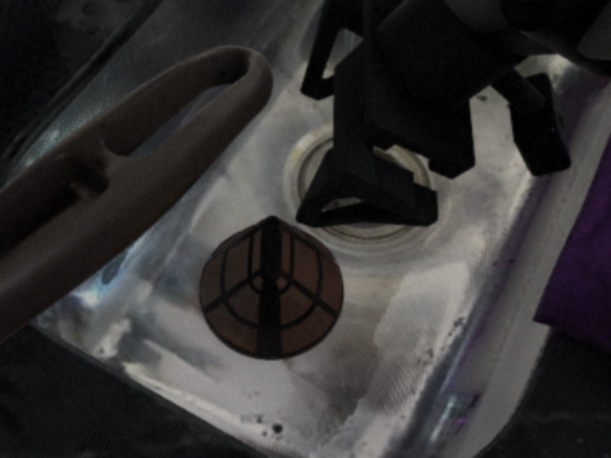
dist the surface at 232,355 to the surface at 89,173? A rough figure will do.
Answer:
About 43 centimeters.
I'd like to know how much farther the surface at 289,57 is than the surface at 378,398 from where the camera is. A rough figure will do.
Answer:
About 17 centimeters.
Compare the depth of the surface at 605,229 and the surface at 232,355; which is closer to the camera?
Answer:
The surface at 605,229.
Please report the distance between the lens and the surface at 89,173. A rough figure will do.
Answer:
About 17 centimeters.
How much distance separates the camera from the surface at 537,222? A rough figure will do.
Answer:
About 63 centimeters.
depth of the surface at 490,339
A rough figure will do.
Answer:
About 57 centimeters.
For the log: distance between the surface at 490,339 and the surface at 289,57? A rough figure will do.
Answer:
About 35 centimeters.
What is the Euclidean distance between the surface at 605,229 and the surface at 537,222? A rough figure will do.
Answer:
About 20 centimeters.
